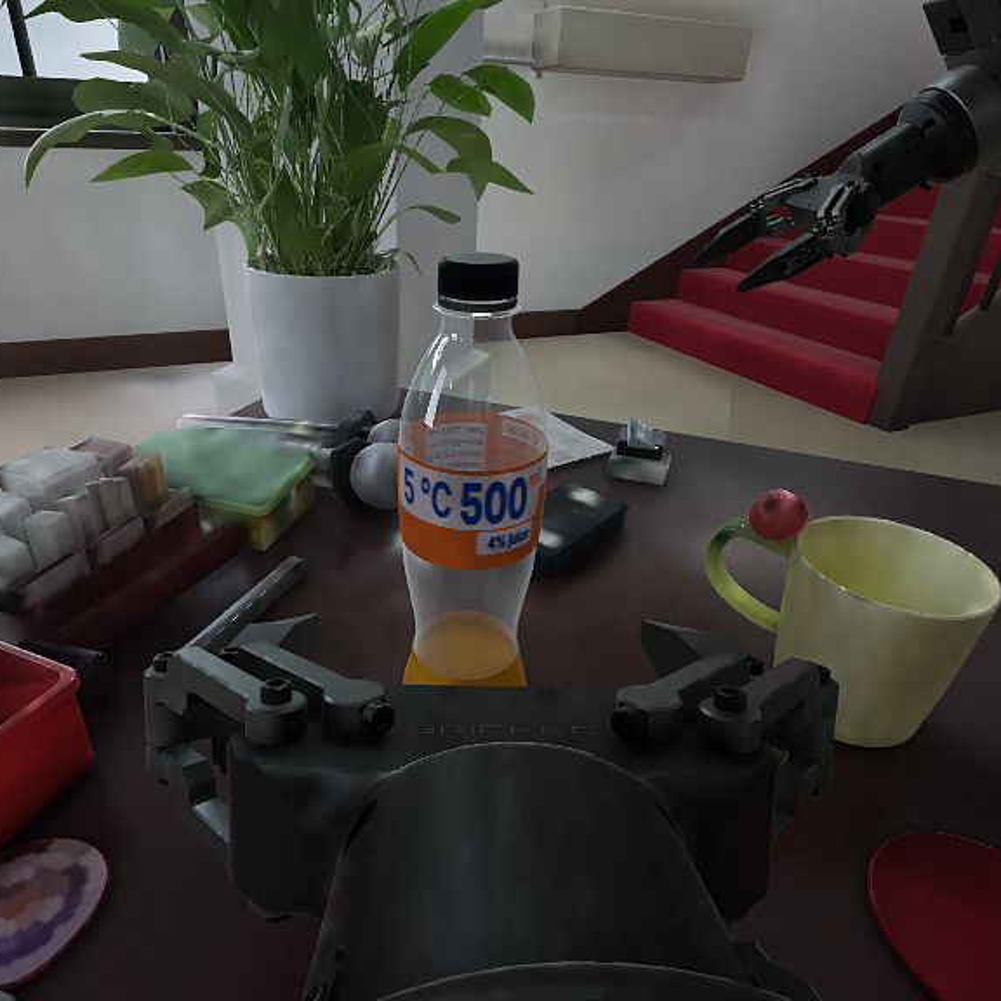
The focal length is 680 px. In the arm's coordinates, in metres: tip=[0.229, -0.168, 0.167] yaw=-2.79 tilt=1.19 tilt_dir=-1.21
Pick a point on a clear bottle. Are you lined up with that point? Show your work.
Clear bottle: at (480, 471)
Going straight down, the gripper lands at: (467, 870)
Gap right in the picture ≈ 0.001 m
Gap up in the picture ≈ 0.051 m
Picture right, in the arm's axes = (cos(yaw), sin(yaw)) = (cos(-2.79), sin(-2.79)) = (-0.939, -0.344)
Picture up, in the arm's axes = (-sin(yaw), cos(yaw)) = (0.344, -0.939)
Move = gap right × picture right + gap up × picture up = 0.001 × (-0.939, -0.344) + 0.051 × (0.344, -0.939) = (0.017, -0.048) m
Target = tip + move = (0.229, -0.168) + (0.017, -0.048) = (0.246, -0.216) m
Distance to move = √(0.017² + (-0.048)²) = 0.051 m
Lined up (within 0.02 m)? 0.051 ≥ 0.02, so no
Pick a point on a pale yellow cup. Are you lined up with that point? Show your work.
Pale yellow cup: at (885, 668)
Going straight down, the gripper lands at: (467, 870)
Gap right in the picture ≈ 0.202 m
Gap up in the picture ≈ 0.069 m
Picture right, in the arm's axes = (cos(yaw), sin(yaw)) = (cos(-2.79), sin(-2.79)) = (-0.939, -0.344)
Picture up, in the arm's axes = (-sin(yaw), cos(yaw)) = (0.344, -0.939)
Move = gap right × picture right + gap up × picture up = 0.202 × (-0.939, -0.344) + 0.069 × (0.344, -0.939) = (-0.166, -0.134) m
Target = tip + move = (0.229, -0.168) + (-0.166, -0.134) = (0.063, -0.302) m
Distance to move = √((-0.166)² + (-0.134)²) = 0.213 m
Lined up (within 0.02 m)? 0.213 ≥ 0.02, so no
